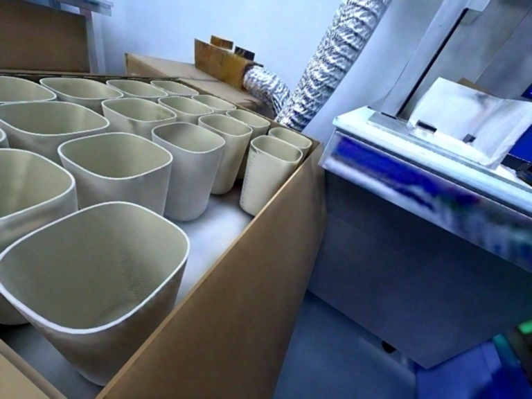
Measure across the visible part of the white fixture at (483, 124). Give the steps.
Physical size ≈ 22.4 cm
Edges: (421, 97), (518, 139)
Size in the image = √((518 − 421)² + (139 − 97)²) = 106 px
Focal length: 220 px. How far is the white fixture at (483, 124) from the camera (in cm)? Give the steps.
Distance from the camera = focal length × physical size / size in the image = 220 × 22.4 / 106 = 46.5 cm
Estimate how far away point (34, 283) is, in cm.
17.3
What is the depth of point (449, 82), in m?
0.514
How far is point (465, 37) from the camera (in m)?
0.700
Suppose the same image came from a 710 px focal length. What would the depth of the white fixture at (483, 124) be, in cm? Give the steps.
Distance from the camera = focal length × physical size / size in the image = 710 × 22.4 / 106 = 150.0 cm
